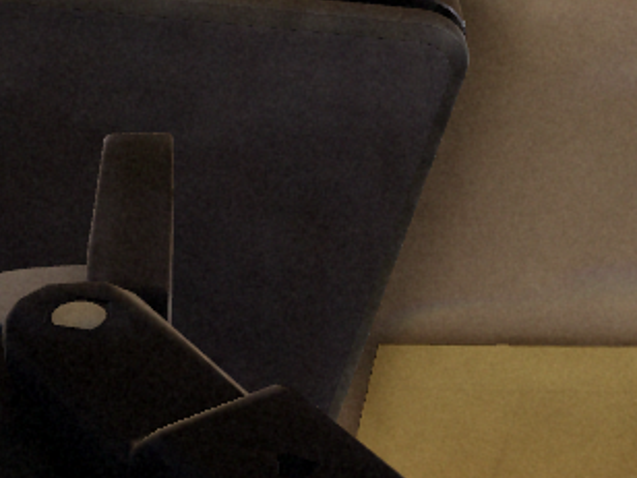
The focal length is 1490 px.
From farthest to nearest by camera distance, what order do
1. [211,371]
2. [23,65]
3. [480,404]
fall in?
[480,404]
[23,65]
[211,371]

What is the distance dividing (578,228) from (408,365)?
0.171ft

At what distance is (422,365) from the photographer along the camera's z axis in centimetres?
33.7

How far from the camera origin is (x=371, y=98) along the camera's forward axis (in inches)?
10.05

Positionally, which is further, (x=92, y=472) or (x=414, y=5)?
(x=414, y=5)

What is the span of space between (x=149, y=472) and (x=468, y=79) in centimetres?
18.7

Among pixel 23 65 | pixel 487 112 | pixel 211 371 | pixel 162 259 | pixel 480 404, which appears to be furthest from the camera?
pixel 480 404

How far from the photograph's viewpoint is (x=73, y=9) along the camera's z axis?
0.235 metres

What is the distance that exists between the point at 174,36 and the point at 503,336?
128 millimetres

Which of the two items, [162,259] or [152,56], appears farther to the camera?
[152,56]

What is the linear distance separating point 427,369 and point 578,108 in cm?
8.0

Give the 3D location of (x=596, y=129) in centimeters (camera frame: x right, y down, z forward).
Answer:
(5.3, -2.1, 28.9)

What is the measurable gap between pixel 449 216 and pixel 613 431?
0.087m

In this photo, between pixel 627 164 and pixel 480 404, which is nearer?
pixel 627 164

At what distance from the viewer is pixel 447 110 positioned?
260 millimetres

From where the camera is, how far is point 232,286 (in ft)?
0.954

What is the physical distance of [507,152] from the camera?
0.292 meters

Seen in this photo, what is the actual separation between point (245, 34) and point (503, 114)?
2.52 inches

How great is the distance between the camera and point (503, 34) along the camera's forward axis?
26.9cm

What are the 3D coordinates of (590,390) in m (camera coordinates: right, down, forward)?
(0.062, 0.035, 0.348)

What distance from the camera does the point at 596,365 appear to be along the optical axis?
1.121 ft

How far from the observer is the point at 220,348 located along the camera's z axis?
0.305 meters

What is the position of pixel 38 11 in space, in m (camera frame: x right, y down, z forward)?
(-0.045, -0.036, 0.235)
